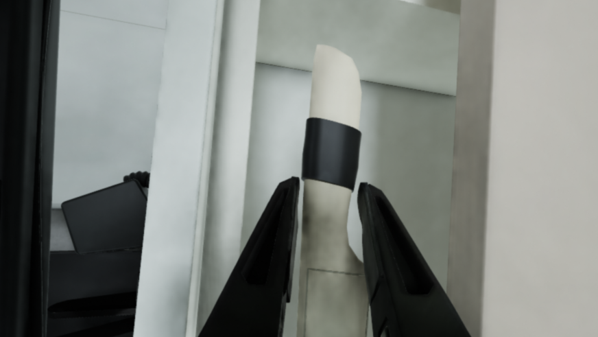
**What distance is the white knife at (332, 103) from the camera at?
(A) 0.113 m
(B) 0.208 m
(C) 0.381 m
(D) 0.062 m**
A

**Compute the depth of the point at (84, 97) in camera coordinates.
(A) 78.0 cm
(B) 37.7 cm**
A

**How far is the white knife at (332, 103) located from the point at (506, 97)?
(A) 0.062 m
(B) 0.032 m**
A

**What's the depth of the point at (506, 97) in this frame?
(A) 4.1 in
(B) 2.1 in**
A

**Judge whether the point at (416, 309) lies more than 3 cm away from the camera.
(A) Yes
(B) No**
A

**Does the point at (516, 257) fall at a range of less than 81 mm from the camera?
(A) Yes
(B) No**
B

